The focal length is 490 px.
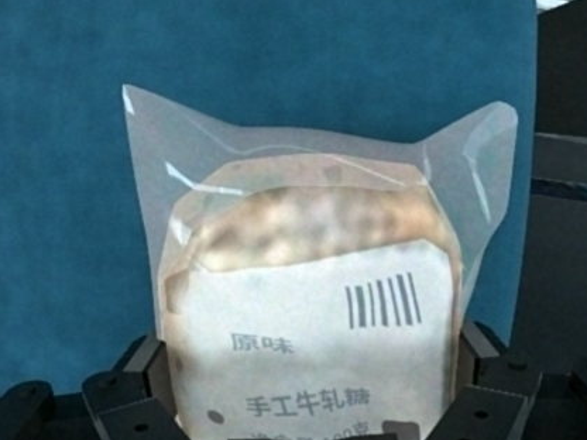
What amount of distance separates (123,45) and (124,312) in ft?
0.40

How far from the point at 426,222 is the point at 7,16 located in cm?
21.1

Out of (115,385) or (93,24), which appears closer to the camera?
(115,385)

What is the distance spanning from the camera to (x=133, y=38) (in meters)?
0.20

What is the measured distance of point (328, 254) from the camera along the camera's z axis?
0.366 ft

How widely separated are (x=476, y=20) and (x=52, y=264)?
22.5 centimetres

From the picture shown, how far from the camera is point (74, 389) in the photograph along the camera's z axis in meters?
0.23

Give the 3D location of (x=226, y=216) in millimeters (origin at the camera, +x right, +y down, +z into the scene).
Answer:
(-16, -1, 116)

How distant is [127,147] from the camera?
0.678ft

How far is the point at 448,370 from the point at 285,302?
46mm

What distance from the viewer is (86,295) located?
0.725 feet

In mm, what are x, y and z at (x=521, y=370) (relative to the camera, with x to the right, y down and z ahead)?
(50, 32, 96)

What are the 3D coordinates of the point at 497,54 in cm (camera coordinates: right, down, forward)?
(8.8, -7.4, 19.5)

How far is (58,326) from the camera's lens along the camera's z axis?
0.738 ft

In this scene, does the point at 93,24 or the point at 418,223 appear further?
the point at 93,24

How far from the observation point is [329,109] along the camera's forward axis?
0.20 meters

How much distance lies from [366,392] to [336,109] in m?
0.12

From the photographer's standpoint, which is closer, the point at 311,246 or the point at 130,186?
the point at 311,246

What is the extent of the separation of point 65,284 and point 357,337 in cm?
16.6

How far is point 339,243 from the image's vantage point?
0.368 feet

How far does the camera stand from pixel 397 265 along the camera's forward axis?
0.11 metres
